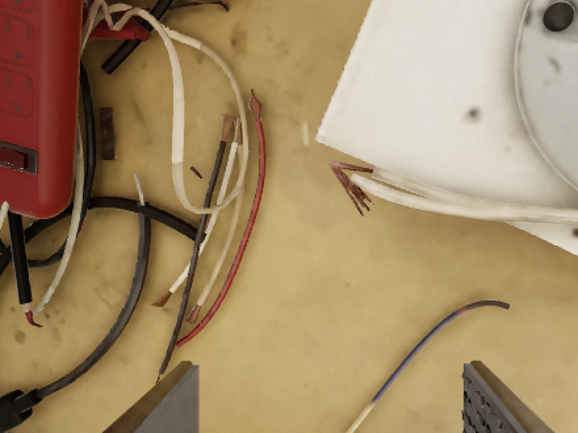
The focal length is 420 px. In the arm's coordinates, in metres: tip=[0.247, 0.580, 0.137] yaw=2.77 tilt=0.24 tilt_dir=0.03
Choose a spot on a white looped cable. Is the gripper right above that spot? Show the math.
White looped cable: pixel (177, 105)
Where the gripper would land: (384, 276)
Offset right in the image: about -0.110 m
Offset up in the image: about 0.108 m
Image right, in the arm's axes = (cos(yaw), sin(yaw)) = (cos(2.77), sin(2.77)) = (-0.932, 0.363)
Image up, in the arm's axes = (-sin(yaw), cos(yaw)) = (-0.363, -0.932)
Move = offset right * image right + offset up * image up = -0.110 * (-0.932, 0.363) + 0.108 * (-0.363, -0.932) = (0.063, -0.141) m
New position = tip + move = (0.247, 0.580) + (0.063, -0.141) = (0.310, 0.439) m
Distance to move = sqrt(0.063^2 + (-0.141)^2) = 0.154 m
Lined up (within 0.02 m)? 0.154 >= 0.02, so no
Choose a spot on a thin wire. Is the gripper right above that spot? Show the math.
Thin wire: pixel (361, 416)
Where the gripper would land: (384, 276)
Offset right in the image: about -0.015 m
Offset up in the image: about -0.097 m
Image right, in the arm's axes = (cos(yaw), sin(yaw)) = (cos(2.77), sin(2.77)) = (-0.932, 0.363)
Image up, in the arm's axes = (-sin(yaw), cos(yaw)) = (-0.363, -0.932)
Move = offset right * image right + offset up * image up = -0.015 * (-0.932, 0.363) + (-0.097) * (-0.363, -0.932) = (0.049, 0.085) m
New position = tip + move = (0.247, 0.580) + (0.049, 0.085) = (0.296, 0.665) m
Distance to move = sqrt(0.049^2 + 0.085^2) = 0.098 m
Lined up (within 0.02 m)? 0.098 >= 0.02, so no
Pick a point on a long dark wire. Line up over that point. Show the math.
Long dark wire: pixel (201, 221)
Where the gripper would land: (384, 276)
Offset right in the image: about -0.123 m
Offset up in the image: about 0.036 m
Image right, in the arm's axes = (cos(yaw), sin(yaw)) = (cos(2.77), sin(2.77)) = (-0.932, 0.363)
Image up, in the arm's axes = (-sin(yaw), cos(yaw)) = (-0.363, -0.932)
Move = offset right * image right + offset up * image up = -0.123 * (-0.932, 0.363) + 0.036 * (-0.363, -0.932) = (0.102, -0.078) m
New position = tip + move = (0.247, 0.580) + (0.102, -0.078) = (0.349, 0.502) m
Distance to move = sqrt(0.102^2 + (-0.078)^2) = 0.128 m
Lined up before the move (within 0.02 m)? 0.128 >= 0.02, so no
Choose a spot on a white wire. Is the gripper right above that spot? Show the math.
White wire: pixel (506, 210)
Where the gripper would land: (384, 276)
Offset right in the image: about 0.055 m
Offset up in the image: about 0.059 m
Image right, in the arm's axes = (cos(yaw), sin(yaw)) = (cos(2.77), sin(2.77)) = (-0.932, 0.363)
Image up, in the arm's axes = (-sin(yaw), cos(yaw)) = (-0.363, -0.932)
Move = offset right * image right + offset up * image up = 0.055 * (-0.932, 0.363) + 0.059 * (-0.363, -0.932) = (-0.073, -0.035) m
New position = tip + move = (0.247, 0.580) + (-0.073, -0.035) = (0.174, 0.545) m
Distance to move = sqrt((-0.073)^2 + (-0.035)^2) = 0.081 m
Lined up (within 0.02 m)? 0.081 >= 0.02, so no
